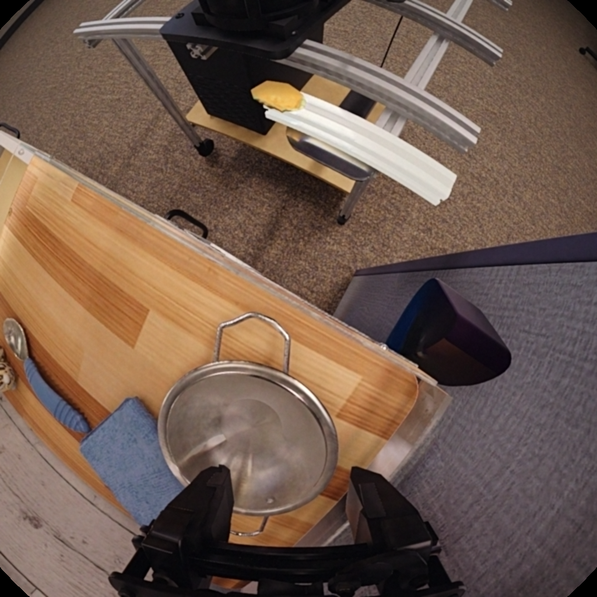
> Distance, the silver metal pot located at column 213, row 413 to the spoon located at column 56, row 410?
Close to 13.6 centimeters.
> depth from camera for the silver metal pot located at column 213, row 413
I'd estimate 15.3 centimeters.
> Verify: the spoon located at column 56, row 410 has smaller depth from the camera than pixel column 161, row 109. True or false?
true
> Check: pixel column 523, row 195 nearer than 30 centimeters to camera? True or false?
false
